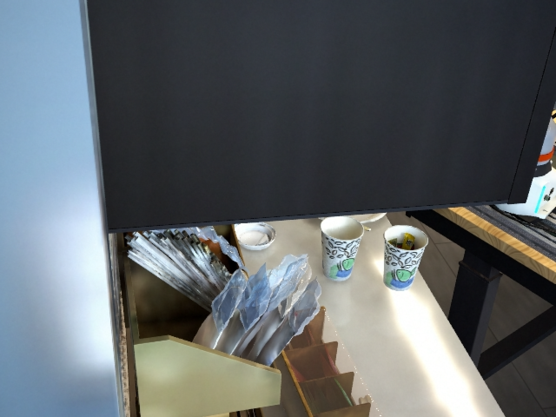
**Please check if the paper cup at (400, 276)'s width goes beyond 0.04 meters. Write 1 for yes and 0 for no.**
1

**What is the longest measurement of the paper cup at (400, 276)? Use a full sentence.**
The longest measurement of the paper cup at (400, 276) is around 0.13 meters.

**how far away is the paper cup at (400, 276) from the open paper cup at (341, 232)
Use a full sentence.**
From the open paper cup at (341, 232) to the paper cup at (400, 276) it is 0.15 meters.

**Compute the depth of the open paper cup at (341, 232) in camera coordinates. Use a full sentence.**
The camera depth at the open paper cup at (341, 232) is 1.49 meters.

